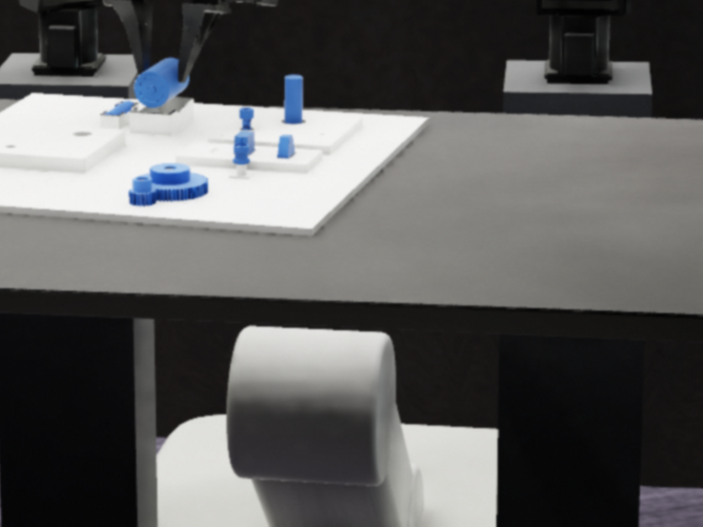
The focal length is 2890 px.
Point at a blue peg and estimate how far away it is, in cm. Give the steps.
Location: (291, 110)
Edges: (293, 75), (293, 123)
Size in the image = 123 - 75 = 48 px
Real size: about 4.3 cm
Distance from the camera = focal length * real size / size in the image = 2890 * 4.3 / 48 = 258.9 cm
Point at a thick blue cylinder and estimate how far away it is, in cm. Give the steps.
Location: (157, 89)
Edges: (149, 68), (171, 98)
Size in the image = sqrt((171 - 149)^2 + (98 - 68)^2) = 37 px
Real size: about 3.3 cm
Distance from the camera = focal length * real size / size in the image = 2890 * 3.3 / 37 = 257.8 cm
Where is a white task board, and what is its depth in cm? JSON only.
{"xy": [77, 171], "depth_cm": 243.7}
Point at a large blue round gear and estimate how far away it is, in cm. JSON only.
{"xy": [166, 179], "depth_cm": 235.8}
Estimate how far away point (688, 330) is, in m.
2.079
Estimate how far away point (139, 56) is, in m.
2.581
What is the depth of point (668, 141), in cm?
254.8
